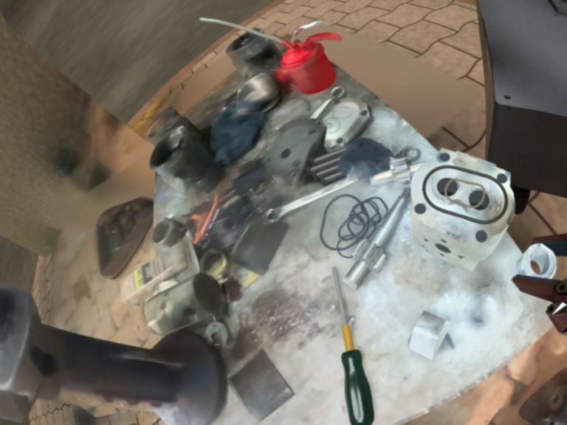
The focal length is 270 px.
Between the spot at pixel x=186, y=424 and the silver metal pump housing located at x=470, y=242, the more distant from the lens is the spot at pixel x=186, y=424.
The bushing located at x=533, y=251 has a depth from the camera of 17 cm.
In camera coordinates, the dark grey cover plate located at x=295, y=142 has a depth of 47 cm.
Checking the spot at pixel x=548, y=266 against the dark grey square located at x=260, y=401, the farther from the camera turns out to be the dark grey square located at x=260, y=401.
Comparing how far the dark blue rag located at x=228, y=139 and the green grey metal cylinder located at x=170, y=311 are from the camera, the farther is the dark blue rag.
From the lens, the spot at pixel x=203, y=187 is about 56 cm away.
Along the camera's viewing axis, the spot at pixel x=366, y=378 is 26 cm out.
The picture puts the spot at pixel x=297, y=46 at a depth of 49 cm.
